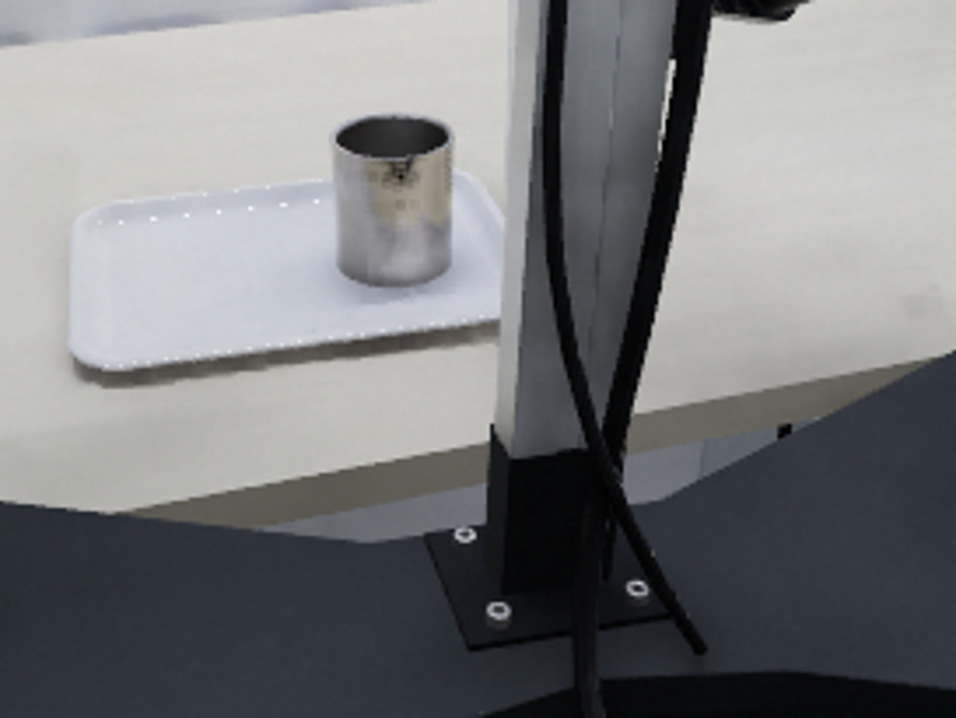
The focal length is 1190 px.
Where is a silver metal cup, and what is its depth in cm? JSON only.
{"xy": [414, 208], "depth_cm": 65.7}
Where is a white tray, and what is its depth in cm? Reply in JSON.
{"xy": [246, 260], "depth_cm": 71.5}
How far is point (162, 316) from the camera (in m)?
0.662
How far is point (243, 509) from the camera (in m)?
0.540
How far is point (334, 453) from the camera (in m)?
0.554
